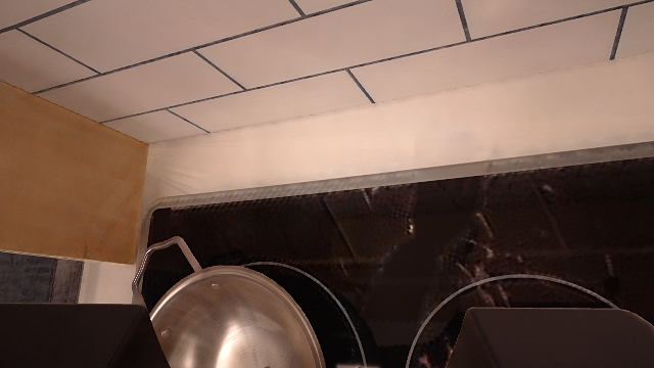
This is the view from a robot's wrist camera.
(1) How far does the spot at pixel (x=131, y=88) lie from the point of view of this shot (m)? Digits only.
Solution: 0.21
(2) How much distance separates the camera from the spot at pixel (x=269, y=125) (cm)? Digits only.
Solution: 24
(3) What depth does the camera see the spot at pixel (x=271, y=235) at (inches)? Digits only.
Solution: 9
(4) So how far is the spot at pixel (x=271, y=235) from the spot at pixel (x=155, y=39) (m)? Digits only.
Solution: 0.10
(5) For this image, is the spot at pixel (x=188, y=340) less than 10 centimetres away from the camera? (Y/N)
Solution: N.
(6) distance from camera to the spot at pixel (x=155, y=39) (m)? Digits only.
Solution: 0.17
